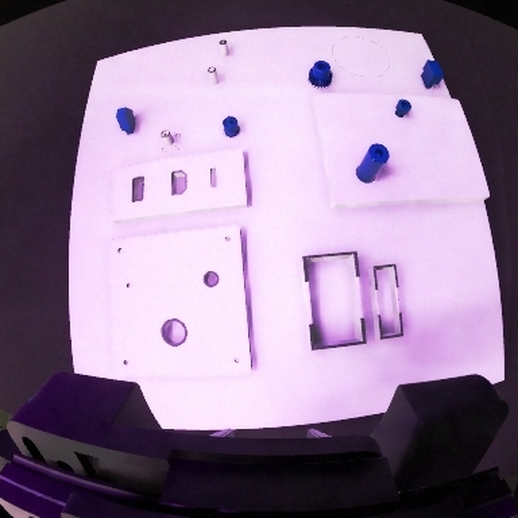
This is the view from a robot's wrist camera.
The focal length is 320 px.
I'm aiming for the blue upright peg at (377, 163): left or right from here? Right
Check: the surface at (57, 313) lies to the left of the end effector? (Y/N) Y
Across and up/down, how far is the surface at (132, 236) from where the TCP is pointing? (Unit: centimeters) Left by 11.2 cm and up by 7.2 cm
After a 14 cm push forward along its pointing axis, is the end effector still shy of the blue upright peg at (377, 163)? (Y/N) N
